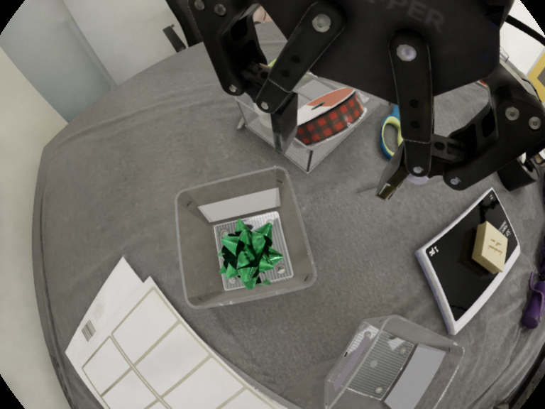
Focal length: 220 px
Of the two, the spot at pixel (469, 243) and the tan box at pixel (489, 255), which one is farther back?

spot at pixel (469, 243)

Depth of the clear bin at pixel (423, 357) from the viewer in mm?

150

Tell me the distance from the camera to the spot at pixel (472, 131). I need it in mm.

68

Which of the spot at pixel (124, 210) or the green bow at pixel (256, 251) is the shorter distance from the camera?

green bow at pixel (256, 251)

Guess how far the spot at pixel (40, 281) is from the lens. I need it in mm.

224

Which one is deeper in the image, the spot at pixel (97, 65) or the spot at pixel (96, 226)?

spot at pixel (97, 65)

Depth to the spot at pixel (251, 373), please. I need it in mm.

183

